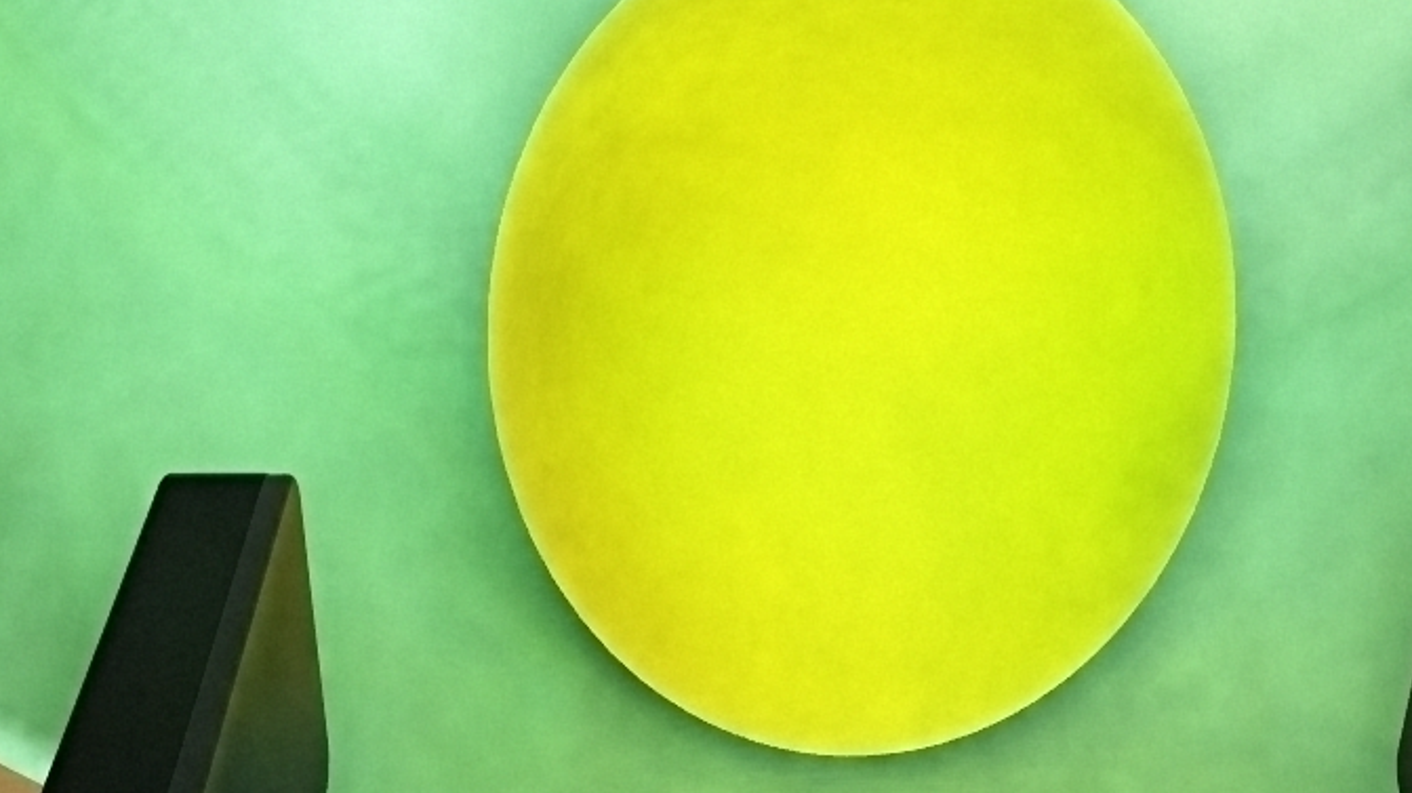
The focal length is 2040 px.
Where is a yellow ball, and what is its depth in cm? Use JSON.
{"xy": [788, 196], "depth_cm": 11.6}
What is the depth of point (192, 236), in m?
0.156
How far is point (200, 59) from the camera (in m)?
0.157
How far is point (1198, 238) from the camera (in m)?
0.125
